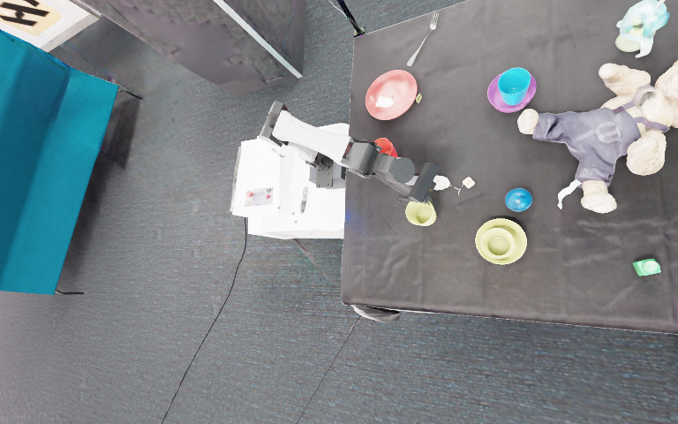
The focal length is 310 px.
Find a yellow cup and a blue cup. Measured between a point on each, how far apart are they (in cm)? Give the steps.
Yellow cup: at (415, 208), depth ≈ 91.7 cm
Blue cup: at (514, 89), depth ≈ 90.5 cm
Difference in the image plane ≈ 44.3 cm
Depth difference = 91.7 − 90.5 = 1.2 cm
Distance = √(difference in the image plane² + depth difference²) = √(44.3² + 1.2²) = 44.3 cm
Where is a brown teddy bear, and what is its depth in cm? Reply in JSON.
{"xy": [616, 122], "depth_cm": 71.4}
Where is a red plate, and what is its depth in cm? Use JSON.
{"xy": [395, 86], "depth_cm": 109.7}
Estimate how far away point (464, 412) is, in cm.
131.6
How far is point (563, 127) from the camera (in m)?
0.776
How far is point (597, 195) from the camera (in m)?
0.682
